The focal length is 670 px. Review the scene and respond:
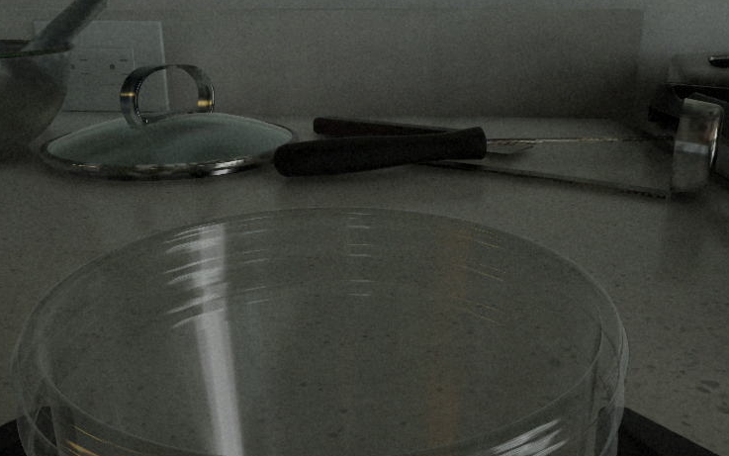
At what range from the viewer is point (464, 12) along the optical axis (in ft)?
1.96

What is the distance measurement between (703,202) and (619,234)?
0.276ft

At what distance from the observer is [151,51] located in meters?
0.63

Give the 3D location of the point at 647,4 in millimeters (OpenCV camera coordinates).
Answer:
(258, -204, 605)

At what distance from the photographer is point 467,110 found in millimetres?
626

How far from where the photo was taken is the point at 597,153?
47.6 centimetres

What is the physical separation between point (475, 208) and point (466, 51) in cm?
30.0

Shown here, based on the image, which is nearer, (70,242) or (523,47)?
(70,242)

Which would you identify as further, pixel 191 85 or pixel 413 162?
pixel 191 85

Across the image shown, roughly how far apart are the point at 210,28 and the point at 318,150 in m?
0.28

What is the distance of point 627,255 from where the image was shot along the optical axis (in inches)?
11.26

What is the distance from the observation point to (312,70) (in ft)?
2.05

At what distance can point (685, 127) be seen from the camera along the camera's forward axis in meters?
0.35

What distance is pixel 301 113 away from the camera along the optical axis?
2.097ft

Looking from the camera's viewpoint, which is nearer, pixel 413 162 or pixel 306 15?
pixel 413 162

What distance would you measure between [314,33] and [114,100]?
0.21 m

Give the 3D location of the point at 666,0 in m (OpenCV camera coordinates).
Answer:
(0.274, -0.207, 0.602)
